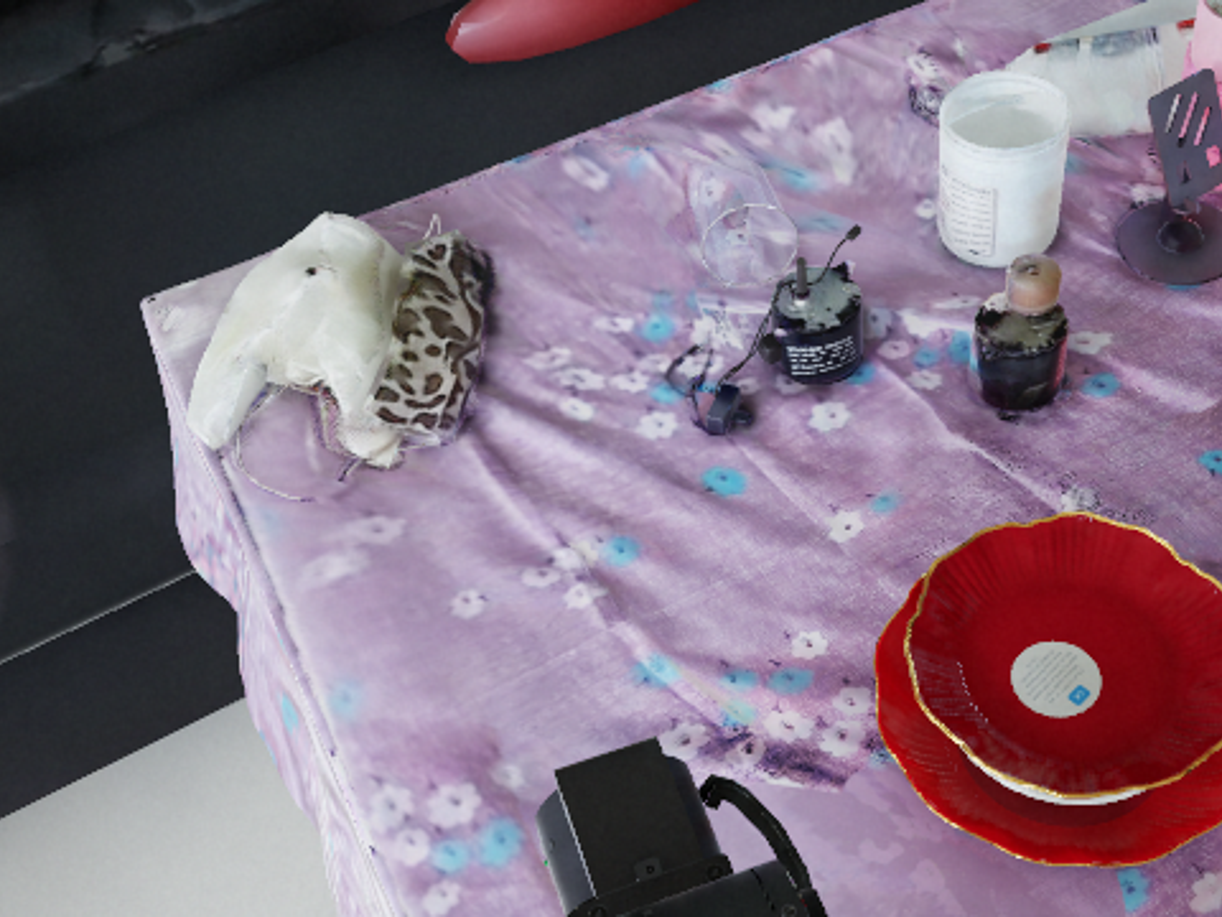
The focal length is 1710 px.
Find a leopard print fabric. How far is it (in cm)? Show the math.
Location: (434, 365)
Edge pixels: (392, 315), (480, 339)
Size in the image = √((480 - 392)² + (339 - 315)²) = 91 px
Real size ≈ 6.3 cm
Distance = focal length × real size / size in the image = 1710 × 6.3 / 91 = 118.4 cm
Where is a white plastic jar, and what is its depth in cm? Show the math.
Location: (1004, 156)
Edge pixels: (1002, 267), (1006, 69)
Size in the image = √((1006 - 1002)² + (267 - 69)²) = 198 px
Real size ≈ 13.5 cm
Distance = focal length × real size / size in the image = 1710 × 13.5 / 198 = 116.6 cm
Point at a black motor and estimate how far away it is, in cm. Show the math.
Location: (1024, 319)
Edge pixels: (1019, 257), (1019, 410)
Size in the image = 410 - 257 = 153 px
Real size ≈ 10.0 cm
Distance = focal length × real size / size in the image = 1710 × 10.0 / 153 = 111.8 cm
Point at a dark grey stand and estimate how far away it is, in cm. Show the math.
Location: (1197, 235)
Edge pixels: (1160, 91), (1184, 285)
Size in the image = √((1184 - 1160)² + (285 - 91)²) = 195 px
Real size ≈ 13.7 cm
Distance = focal length × real size / size in the image = 1710 × 13.7 / 195 = 120.1 cm
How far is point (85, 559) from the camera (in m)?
1.619
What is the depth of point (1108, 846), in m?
0.907
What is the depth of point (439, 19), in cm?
200.7
